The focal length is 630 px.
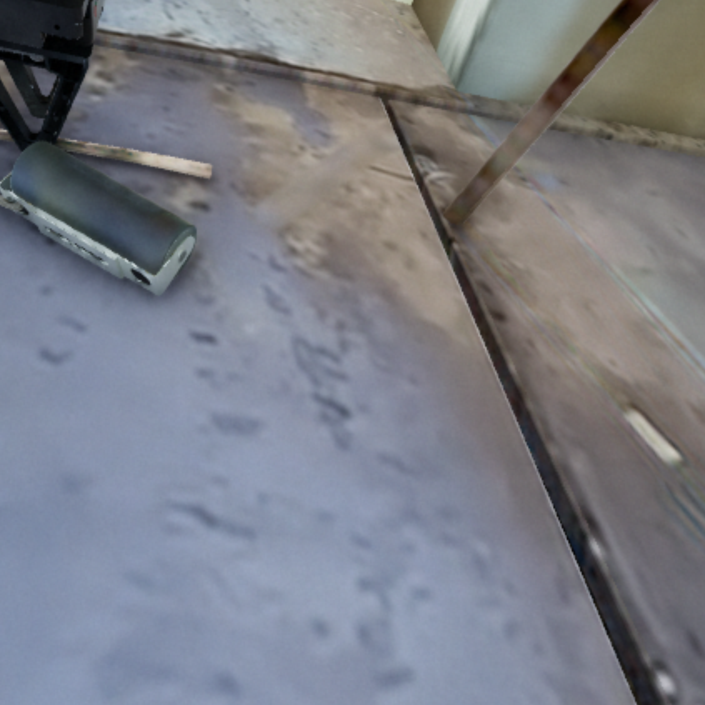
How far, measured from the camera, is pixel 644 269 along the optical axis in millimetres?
500

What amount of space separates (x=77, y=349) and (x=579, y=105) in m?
0.536

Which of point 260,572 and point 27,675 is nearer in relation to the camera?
point 27,675

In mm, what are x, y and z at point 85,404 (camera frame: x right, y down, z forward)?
(-120, 23, 276)

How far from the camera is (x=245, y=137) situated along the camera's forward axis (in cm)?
44.2

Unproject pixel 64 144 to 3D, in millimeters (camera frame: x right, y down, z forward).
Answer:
(-172, -124, 369)

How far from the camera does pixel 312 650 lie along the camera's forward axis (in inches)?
9.50

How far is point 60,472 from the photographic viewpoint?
0.830 feet

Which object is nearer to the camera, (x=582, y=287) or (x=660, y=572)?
(x=660, y=572)

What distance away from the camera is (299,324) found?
0.347m

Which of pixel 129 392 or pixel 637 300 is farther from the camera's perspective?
pixel 637 300

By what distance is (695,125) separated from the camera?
0.675 meters

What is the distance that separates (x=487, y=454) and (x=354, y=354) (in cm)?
8.9

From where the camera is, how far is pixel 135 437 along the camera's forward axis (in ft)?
0.897

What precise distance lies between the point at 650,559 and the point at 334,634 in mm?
177

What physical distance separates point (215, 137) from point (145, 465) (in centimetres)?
25.7

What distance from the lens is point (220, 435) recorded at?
288 mm
